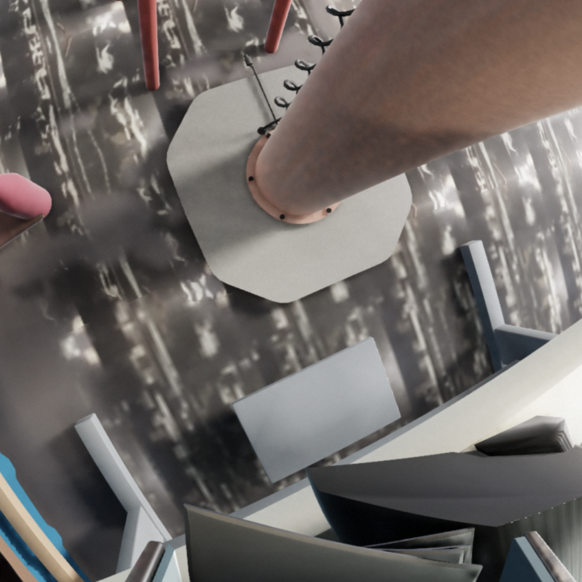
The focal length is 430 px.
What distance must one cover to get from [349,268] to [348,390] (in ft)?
0.842

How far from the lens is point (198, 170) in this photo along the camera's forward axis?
824 mm

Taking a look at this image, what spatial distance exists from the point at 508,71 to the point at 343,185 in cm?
35.7

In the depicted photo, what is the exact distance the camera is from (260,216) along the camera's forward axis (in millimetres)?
856

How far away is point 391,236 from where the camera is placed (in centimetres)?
92.2

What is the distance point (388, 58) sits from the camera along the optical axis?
282 millimetres

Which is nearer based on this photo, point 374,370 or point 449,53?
point 449,53

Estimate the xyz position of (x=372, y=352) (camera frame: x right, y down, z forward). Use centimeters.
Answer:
(16.8, 12.6, 87.3)

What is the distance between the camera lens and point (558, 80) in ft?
0.644

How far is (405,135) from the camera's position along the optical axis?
35.4 cm

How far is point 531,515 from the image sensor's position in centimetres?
8.7

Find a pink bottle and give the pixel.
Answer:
(2,191)

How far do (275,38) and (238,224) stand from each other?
1.342 ft

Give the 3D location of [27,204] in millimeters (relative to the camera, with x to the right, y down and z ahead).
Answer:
(-467, -166, 658)

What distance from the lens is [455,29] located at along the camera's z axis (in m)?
0.212

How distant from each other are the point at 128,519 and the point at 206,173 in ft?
2.377

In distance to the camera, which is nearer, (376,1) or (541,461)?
(541,461)

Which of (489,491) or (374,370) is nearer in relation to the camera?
(489,491)
